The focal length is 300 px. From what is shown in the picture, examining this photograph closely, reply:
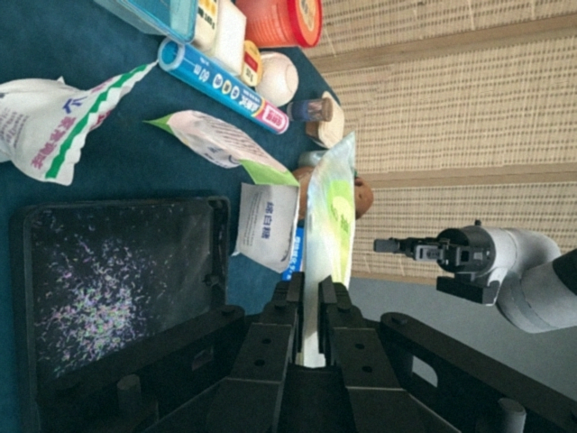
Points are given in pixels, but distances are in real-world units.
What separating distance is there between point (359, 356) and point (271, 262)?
40.8 cm

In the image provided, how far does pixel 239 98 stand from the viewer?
0.48 meters

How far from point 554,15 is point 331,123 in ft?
2.40

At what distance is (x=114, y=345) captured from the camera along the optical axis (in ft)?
1.22

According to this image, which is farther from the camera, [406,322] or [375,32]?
[375,32]

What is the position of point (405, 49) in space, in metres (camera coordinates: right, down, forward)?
(0.407, -0.583, 1.063)

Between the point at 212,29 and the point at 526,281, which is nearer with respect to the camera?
the point at 212,29

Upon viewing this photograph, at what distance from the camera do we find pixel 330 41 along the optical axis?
1140 millimetres

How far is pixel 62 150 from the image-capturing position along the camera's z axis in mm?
180

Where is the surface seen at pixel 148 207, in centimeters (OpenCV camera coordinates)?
(-18.2, -1.1, 39.5)

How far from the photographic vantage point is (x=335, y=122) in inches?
33.39

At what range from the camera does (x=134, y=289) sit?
1.286ft

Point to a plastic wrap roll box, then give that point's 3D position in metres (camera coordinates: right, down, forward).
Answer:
(197,69), at (-0.119, -0.193, 0.399)

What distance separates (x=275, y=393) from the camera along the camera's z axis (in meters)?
0.06

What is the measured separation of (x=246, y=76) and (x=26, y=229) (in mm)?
401

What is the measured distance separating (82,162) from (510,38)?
120.1 cm

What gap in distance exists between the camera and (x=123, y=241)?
1.216ft
